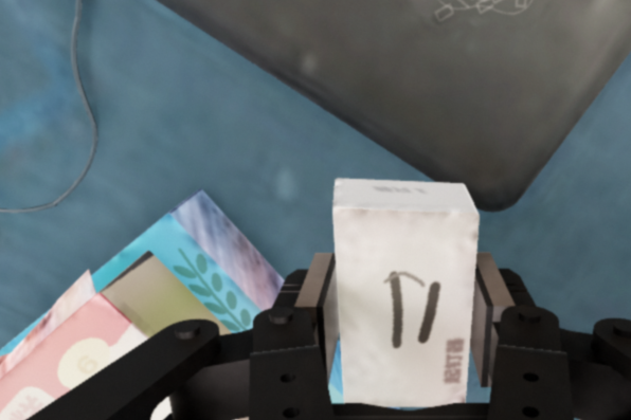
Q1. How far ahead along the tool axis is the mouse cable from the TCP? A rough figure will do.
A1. 12 cm.

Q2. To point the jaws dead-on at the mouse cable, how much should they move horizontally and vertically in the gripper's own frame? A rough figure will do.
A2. That's 14 cm left and 4 cm up.

